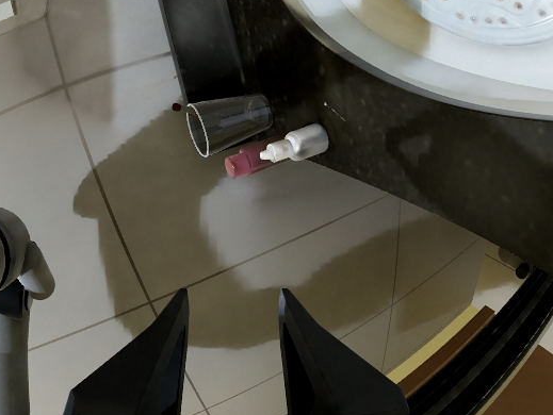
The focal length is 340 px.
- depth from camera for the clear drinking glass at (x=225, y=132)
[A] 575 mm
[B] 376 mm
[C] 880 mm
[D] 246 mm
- B
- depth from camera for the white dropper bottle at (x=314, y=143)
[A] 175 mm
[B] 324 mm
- B
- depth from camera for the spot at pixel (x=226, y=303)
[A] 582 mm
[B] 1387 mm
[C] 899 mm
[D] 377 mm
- A
